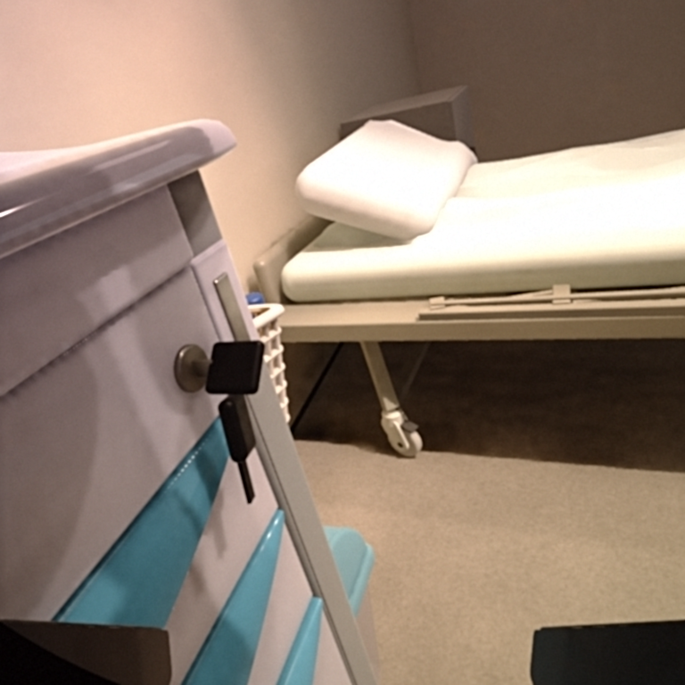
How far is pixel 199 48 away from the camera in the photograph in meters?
1.29

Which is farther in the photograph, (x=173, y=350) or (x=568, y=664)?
(x=173, y=350)

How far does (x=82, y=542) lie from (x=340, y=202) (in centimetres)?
119.0

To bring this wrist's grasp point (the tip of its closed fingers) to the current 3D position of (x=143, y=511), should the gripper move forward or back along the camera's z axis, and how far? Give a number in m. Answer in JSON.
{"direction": "forward", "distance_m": 0.102}

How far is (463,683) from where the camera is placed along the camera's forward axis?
89.5cm

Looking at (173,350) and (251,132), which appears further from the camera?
(251,132)

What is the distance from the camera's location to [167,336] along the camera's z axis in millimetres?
223

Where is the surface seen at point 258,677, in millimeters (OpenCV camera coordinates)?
(-45, 180, 282)

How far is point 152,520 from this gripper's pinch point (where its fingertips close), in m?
0.13

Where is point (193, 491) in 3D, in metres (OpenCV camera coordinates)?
(-0.065, 0.065, 0.228)

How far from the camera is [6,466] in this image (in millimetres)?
158

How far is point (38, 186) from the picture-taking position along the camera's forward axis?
147mm

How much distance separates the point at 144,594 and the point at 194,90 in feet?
4.29

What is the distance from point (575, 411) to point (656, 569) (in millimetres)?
498

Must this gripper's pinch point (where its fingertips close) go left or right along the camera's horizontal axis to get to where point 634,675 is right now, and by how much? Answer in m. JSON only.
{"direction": "right", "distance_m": 0.038}

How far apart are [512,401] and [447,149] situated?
2.499 feet

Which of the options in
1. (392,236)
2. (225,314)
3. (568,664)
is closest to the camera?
(568,664)

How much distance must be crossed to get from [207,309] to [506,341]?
1.69m

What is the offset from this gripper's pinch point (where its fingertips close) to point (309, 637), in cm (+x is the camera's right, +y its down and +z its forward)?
(-2.2, 11.8, 21.5)

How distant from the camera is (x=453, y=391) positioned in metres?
1.64

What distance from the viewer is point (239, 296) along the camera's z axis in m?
0.28

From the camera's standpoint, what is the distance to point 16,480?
160mm

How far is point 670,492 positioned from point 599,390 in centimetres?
39.7

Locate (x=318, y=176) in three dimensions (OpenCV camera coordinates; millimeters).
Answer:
(-58, -412, 1302)

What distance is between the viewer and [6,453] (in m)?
0.16

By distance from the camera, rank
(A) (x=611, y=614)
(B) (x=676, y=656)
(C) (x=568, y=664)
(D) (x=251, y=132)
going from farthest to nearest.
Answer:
1. (D) (x=251, y=132)
2. (A) (x=611, y=614)
3. (C) (x=568, y=664)
4. (B) (x=676, y=656)

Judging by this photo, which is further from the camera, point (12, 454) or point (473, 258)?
point (473, 258)
